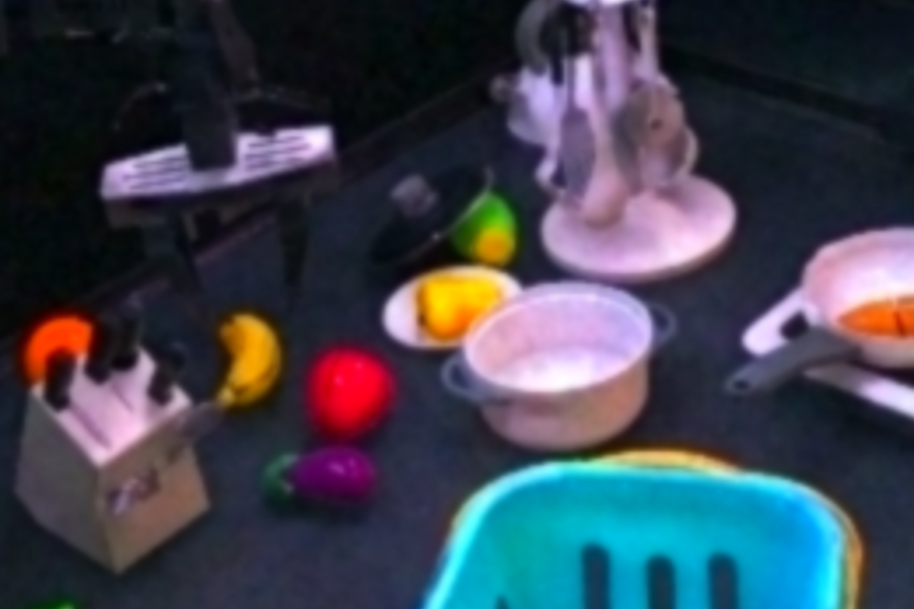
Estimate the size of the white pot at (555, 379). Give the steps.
True size ≈ 12.1 cm
Edge pixels: (477, 318), (643, 402)
Apparent size = √((643 - 477)² + (402 - 318)²) = 186 px
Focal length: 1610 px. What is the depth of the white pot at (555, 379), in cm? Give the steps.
Depth = focal length × true size / apparent size = 1610 × 12.1 / 186 = 104.7 cm
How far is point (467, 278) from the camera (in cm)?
115.9
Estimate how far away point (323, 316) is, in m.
1.167
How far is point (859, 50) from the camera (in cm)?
133.0
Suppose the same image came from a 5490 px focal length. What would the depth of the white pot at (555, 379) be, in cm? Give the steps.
Depth = focal length × true size / apparent size = 5490 × 12.1 / 186 = 357.1 cm
